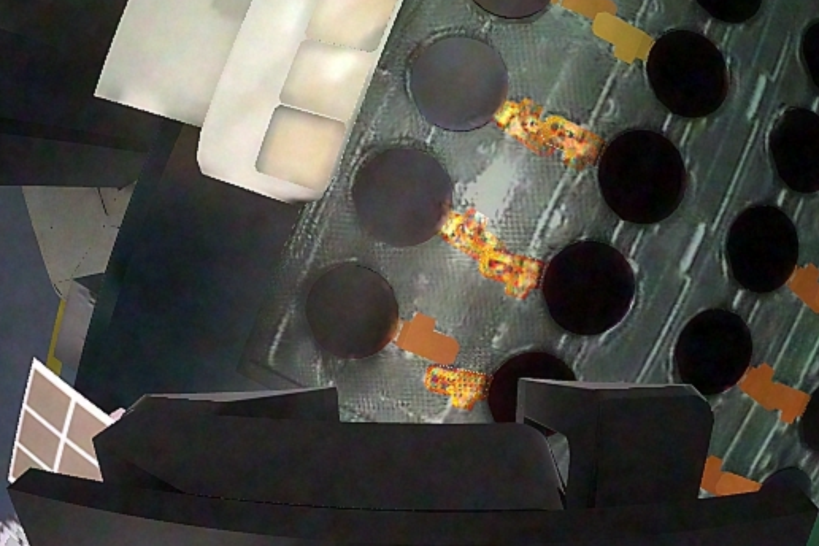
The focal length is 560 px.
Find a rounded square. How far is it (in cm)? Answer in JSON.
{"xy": [286, 149], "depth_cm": 20.0}
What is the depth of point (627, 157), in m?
0.228
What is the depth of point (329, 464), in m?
0.073
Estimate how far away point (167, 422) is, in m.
0.077
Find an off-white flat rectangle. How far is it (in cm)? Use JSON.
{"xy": [183, 42], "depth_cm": 20.5}
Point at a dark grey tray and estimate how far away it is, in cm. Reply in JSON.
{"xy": [476, 159], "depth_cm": 22.9}
